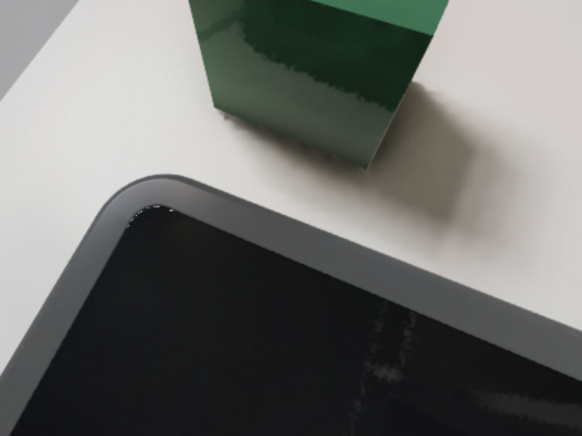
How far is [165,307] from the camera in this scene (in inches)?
2.74

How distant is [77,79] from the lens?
0.287 ft

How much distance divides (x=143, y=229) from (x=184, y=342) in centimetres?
2.2

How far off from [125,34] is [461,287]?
94mm

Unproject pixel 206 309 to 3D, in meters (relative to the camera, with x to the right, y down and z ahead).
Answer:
(-0.016, 0.015, 0.070)

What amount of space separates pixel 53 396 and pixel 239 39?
0.219 feet

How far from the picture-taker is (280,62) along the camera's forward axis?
63mm

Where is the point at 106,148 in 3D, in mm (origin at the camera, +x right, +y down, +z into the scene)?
(-43, -16, 82)

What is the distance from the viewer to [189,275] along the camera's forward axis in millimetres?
71

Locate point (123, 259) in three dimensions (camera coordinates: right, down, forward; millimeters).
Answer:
(-33, 8, 71)

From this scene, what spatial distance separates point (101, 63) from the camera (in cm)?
8.9

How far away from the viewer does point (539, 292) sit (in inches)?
3.12

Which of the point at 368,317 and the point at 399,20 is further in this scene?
the point at 368,317

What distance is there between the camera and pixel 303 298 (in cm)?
7.2

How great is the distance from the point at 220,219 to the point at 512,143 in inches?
2.39

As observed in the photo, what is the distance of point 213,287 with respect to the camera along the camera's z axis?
7.1cm

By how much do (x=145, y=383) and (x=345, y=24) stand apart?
6.3 centimetres

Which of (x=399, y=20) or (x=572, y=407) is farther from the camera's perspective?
(x=572, y=407)

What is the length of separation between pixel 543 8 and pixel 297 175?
0.073 meters

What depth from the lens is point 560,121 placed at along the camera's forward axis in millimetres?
90
